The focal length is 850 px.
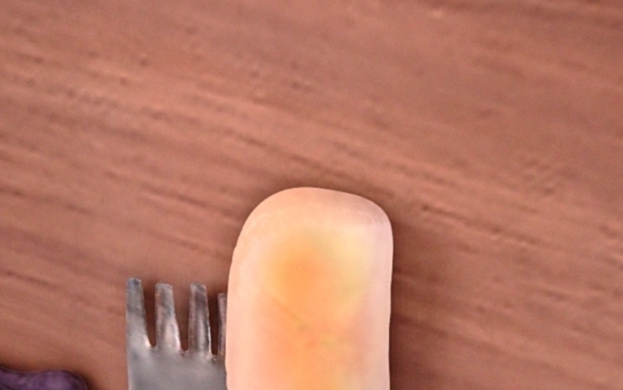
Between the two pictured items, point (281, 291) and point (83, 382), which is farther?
point (83, 382)

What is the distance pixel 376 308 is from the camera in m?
0.162

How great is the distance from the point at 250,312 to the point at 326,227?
2.2cm

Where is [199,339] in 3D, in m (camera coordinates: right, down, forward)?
(-0.025, 0.032, 0.187)

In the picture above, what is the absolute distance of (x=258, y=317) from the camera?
15.8 centimetres

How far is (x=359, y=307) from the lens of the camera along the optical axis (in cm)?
15.8

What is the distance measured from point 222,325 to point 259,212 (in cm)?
3.5

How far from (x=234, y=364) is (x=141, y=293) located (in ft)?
0.105

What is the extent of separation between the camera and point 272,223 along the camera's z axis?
156mm

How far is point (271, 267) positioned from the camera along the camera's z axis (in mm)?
156

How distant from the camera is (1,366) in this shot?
0.656 feet

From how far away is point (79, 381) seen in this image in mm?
195

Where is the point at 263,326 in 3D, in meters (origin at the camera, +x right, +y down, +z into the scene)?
(-0.009, 0.024, 0.158)

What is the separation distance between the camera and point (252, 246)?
0.522 ft

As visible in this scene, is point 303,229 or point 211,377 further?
point 211,377

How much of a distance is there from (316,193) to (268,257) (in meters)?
0.015
